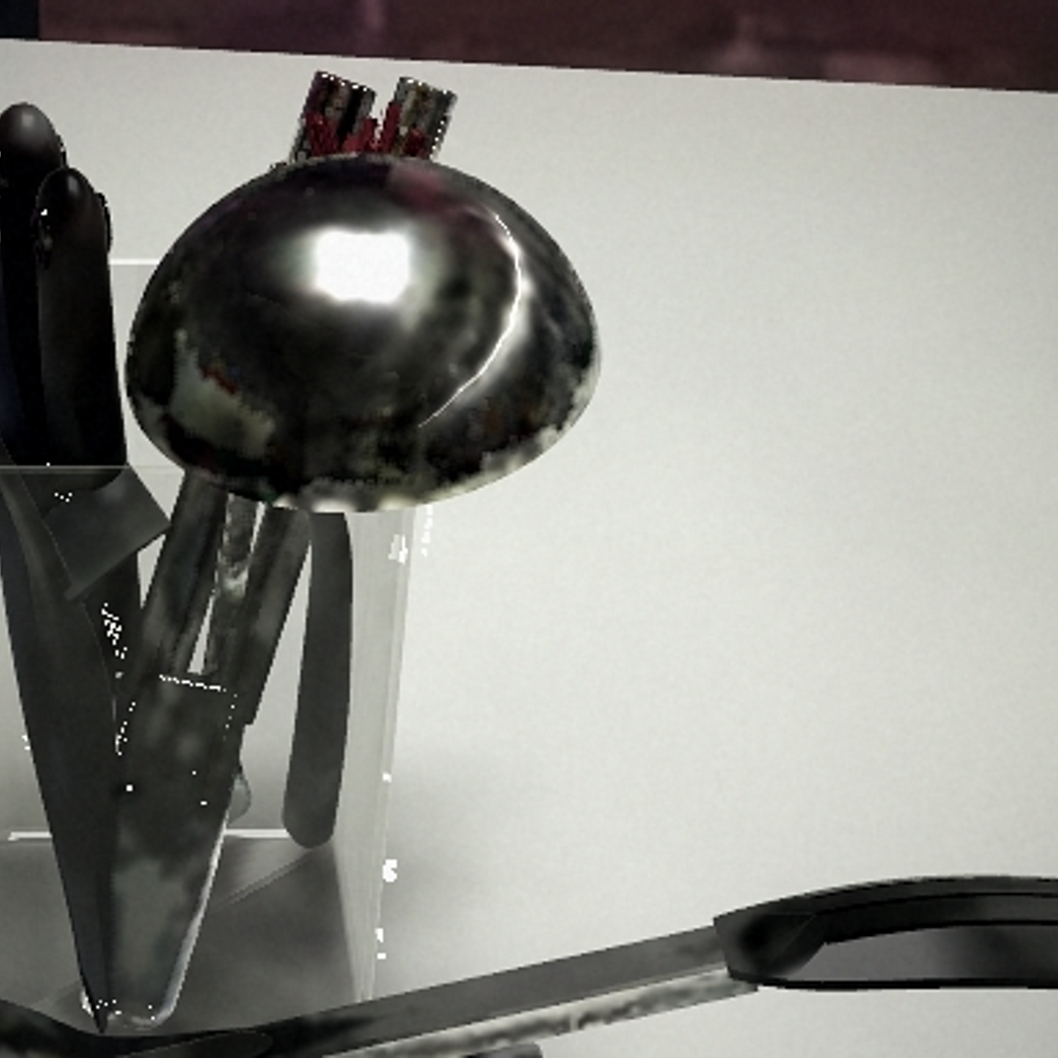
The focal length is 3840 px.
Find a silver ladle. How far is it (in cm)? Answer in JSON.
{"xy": [398, 351], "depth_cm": 67.4}
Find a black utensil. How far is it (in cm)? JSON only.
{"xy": [75, 279], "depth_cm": 83.8}
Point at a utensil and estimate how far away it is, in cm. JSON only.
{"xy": [323, 147], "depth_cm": 79.5}
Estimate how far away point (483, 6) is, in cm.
157.3
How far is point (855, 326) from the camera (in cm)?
126.8
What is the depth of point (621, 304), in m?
1.272
